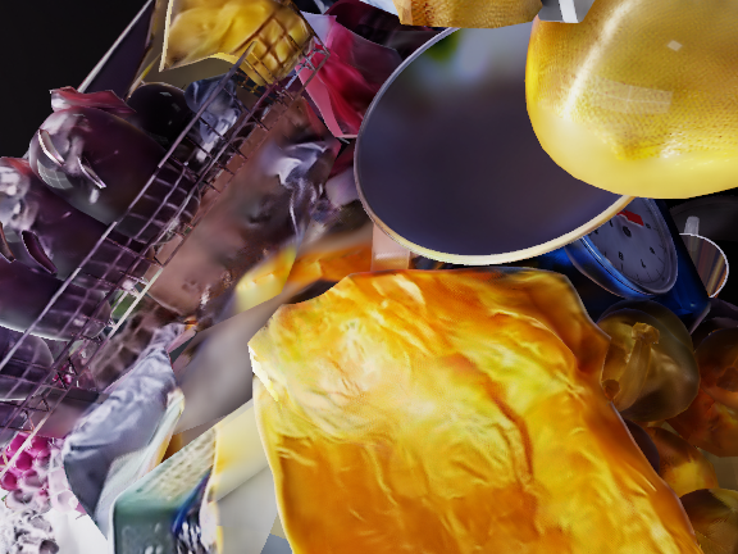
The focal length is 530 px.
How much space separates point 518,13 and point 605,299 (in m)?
0.503

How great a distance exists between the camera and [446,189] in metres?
0.498

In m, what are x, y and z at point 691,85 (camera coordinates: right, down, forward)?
(0.113, -0.067, 0.186)

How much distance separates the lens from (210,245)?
898 mm

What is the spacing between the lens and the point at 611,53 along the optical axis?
194mm

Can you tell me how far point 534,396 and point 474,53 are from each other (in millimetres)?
341

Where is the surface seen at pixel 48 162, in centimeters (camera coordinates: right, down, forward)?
(-33.4, -11.9, 54.8)

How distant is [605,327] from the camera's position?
1.841 ft

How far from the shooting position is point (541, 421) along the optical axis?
51.0 cm

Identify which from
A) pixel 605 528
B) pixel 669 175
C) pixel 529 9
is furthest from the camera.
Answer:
pixel 605 528

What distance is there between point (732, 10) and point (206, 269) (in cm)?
84.0

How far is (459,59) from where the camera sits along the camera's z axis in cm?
52.2

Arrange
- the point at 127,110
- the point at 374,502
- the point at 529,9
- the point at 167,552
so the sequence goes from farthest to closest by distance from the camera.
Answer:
the point at 167,552
the point at 127,110
the point at 374,502
the point at 529,9

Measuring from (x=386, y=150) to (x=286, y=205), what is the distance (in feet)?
1.380

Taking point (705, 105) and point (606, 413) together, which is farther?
point (606, 413)

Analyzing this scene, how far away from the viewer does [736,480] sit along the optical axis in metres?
0.621

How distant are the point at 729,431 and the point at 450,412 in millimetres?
304

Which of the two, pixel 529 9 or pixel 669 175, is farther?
pixel 669 175

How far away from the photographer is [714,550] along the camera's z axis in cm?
45.2

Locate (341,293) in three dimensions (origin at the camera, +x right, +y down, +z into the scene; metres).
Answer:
(-0.030, 0.017, 0.567)

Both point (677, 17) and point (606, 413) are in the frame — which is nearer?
point (677, 17)

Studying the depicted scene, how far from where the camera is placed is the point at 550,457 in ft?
1.640

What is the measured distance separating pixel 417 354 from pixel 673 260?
1.029ft
